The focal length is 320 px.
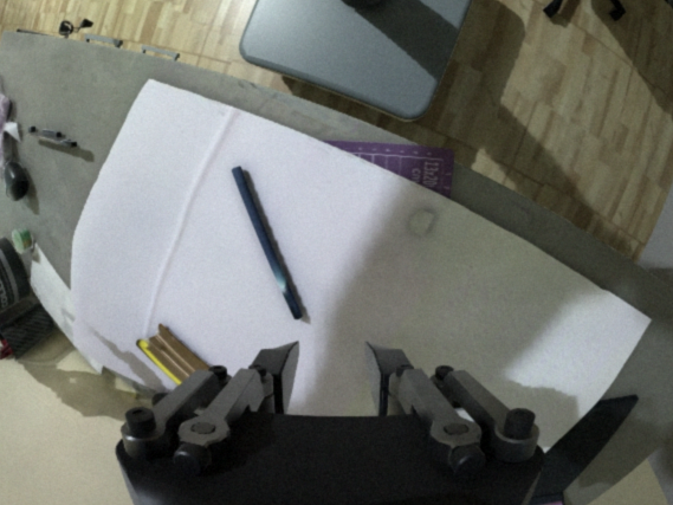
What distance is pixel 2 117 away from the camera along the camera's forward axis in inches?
10.77

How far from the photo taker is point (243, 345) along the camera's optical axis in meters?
0.321

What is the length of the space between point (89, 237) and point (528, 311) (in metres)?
0.463

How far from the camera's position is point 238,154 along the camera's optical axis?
0.245 meters

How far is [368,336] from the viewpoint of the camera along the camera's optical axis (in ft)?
0.938

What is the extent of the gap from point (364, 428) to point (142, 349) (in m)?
0.390

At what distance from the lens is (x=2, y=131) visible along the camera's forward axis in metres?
0.279

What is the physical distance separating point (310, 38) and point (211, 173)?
66.9 cm

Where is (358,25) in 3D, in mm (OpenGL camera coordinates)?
(59, 574, -678)

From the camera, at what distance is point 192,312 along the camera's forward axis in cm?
31.9

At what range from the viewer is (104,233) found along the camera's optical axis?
29.5cm

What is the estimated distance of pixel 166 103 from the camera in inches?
9.26

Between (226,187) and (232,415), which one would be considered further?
(226,187)

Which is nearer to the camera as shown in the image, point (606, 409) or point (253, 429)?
point (253, 429)

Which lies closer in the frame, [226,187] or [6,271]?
[226,187]

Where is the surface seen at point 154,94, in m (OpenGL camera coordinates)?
(-0.165, 0.138, -0.233)

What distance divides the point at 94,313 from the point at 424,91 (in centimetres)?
82.2
